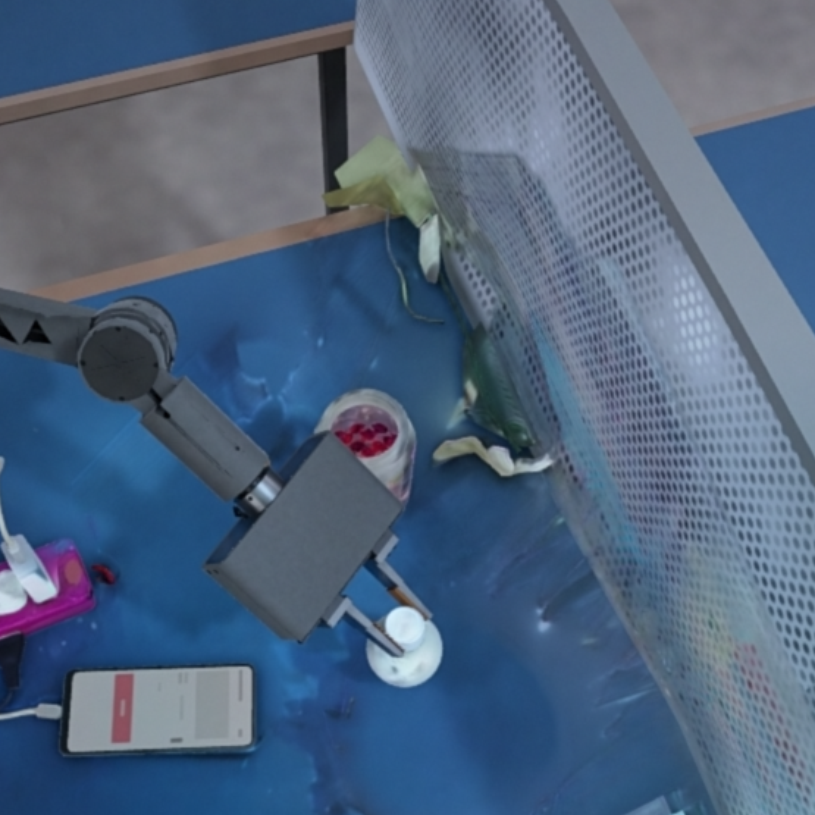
open gripper how much for the phone?
(a) 74 mm (b) 129 mm
(a)
Can you estimate how long the phone is?
(a) 35 mm (b) 161 mm (c) 58 mm (d) 97 mm
(b)
